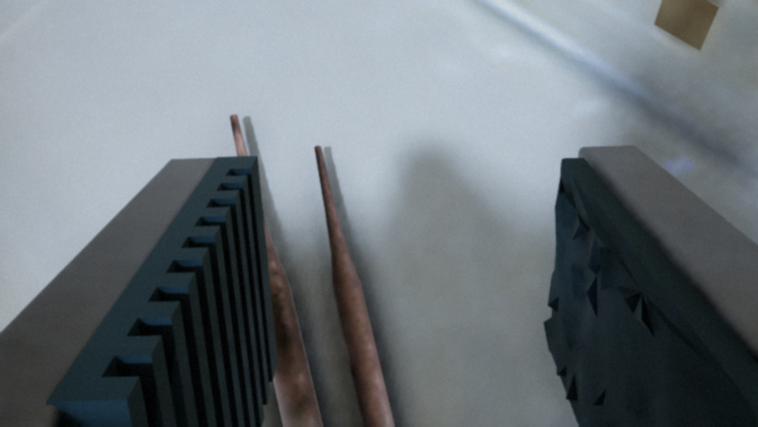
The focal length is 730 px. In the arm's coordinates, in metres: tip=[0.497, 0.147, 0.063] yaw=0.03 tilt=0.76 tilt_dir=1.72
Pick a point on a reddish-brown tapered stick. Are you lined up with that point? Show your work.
Reddish-brown tapered stick: at (346, 275)
Going straight down, the gripper lands at: (441, 359)
Offset right in the picture ≈ -0.017 m
Offset up in the picture ≈ 0.016 m
Picture right, in the arm's axes = (cos(yaw), sin(yaw)) = (cos(0.03), sin(0.03)) = (1.000, 0.030)
Picture up, in the arm's axes = (-sin(yaw), cos(yaw)) = (-0.030, 1.000)
Move = offset right * picture right + offset up * picture up = -0.017 * (1.000, 0.030) + 0.016 * (-0.030, 1.000) = (-0.017, 0.015) m
Target = tip + move = (0.497, 0.147) + (-0.017, 0.015) = (0.480, 0.162) m
Length of the move = sqrt((-0.017)^2 + 0.015^2) = 0.023 m
Lined up (within 0.02 m)? 0.023 >= 0.02, so no
